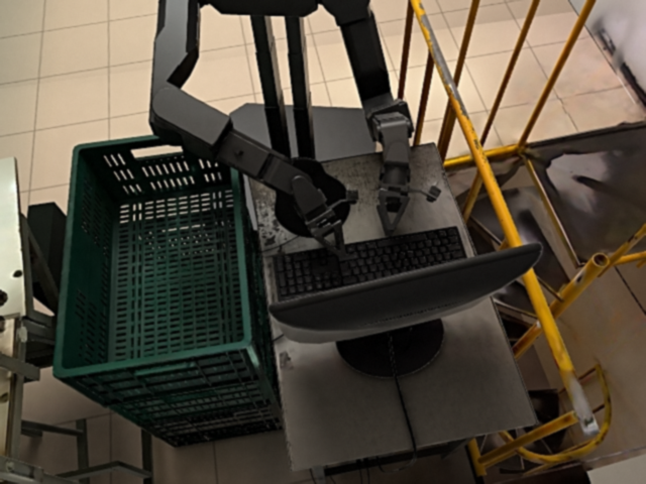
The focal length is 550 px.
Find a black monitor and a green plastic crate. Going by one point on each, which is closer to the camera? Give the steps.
Black monitor: pixel (435, 298), depth ≈ 87.8 cm
Green plastic crate: pixel (96, 380), depth ≈ 113.5 cm
Comparison: 87.8 < 113.5
Closer: black monitor
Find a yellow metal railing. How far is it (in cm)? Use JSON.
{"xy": [446, 76], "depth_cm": 138.4}
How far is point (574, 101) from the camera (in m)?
2.512
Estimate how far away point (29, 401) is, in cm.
192.5
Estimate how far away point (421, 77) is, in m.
2.618
